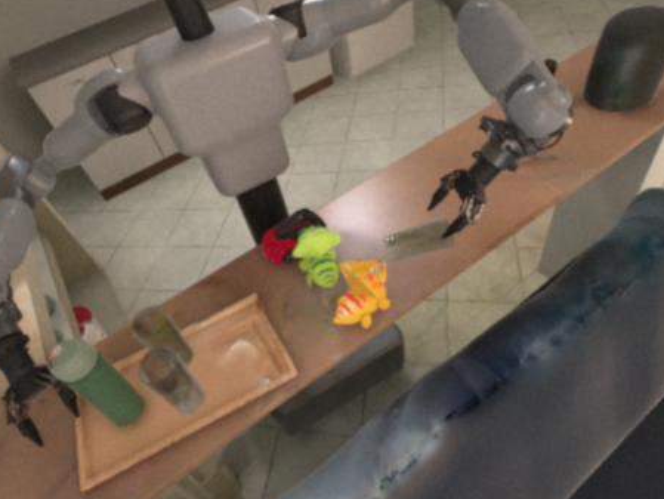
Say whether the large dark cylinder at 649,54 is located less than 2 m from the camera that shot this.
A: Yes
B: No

A

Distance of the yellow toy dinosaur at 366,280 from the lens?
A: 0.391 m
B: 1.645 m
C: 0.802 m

C

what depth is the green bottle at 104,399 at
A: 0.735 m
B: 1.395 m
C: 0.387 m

A

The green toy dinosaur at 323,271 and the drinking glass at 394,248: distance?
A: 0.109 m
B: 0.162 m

B

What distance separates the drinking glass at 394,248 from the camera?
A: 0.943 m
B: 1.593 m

A

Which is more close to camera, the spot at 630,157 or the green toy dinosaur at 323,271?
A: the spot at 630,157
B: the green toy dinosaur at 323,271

B

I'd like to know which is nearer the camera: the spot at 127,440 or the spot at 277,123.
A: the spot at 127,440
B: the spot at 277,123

A

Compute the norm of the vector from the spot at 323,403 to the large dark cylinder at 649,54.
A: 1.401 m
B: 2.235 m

A

